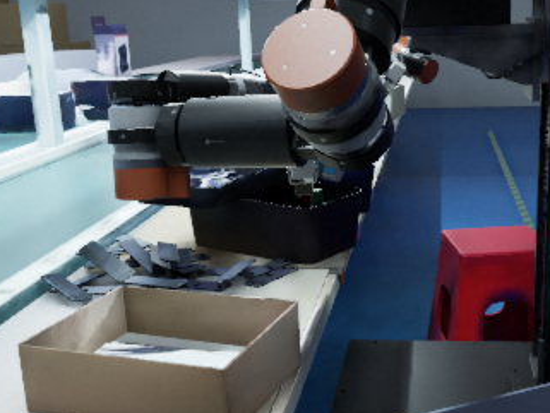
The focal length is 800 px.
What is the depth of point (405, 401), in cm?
150.9
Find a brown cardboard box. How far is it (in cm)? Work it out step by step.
Position in the image: (131, 384)
Edge pixels: (19, 350), (291, 373)
Size in pixels = √((291 - 19)² + (373 - 350)²) = 273 px
Actual size ≈ 24.6 cm
Distance from the camera = focal length × actual size / size in pixels = 800 × 24.6 / 273 = 72.1 cm
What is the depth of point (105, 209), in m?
1.546
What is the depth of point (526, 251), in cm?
216.0
